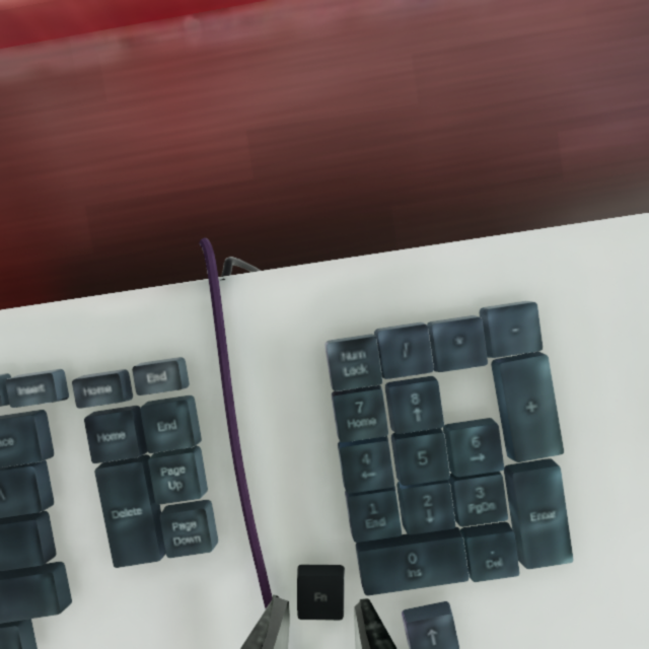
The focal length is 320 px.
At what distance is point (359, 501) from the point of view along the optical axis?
0.10 m

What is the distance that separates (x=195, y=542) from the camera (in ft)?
0.34

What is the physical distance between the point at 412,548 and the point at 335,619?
34 mm

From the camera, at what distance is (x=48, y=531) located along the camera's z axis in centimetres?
10.5

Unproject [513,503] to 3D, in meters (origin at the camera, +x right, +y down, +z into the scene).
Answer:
(0.060, 0.057, 0.102)

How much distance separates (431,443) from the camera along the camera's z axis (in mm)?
100

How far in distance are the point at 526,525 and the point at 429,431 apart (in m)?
0.04

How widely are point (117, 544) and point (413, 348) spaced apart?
11.3 centimetres

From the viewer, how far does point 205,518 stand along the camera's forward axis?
0.10 m

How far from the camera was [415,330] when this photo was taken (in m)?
0.10

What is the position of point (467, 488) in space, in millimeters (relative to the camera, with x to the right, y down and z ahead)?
(45, 51, 101)

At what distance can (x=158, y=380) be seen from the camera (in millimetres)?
100

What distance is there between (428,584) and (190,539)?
0.08 m

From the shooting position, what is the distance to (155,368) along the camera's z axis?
0.10m
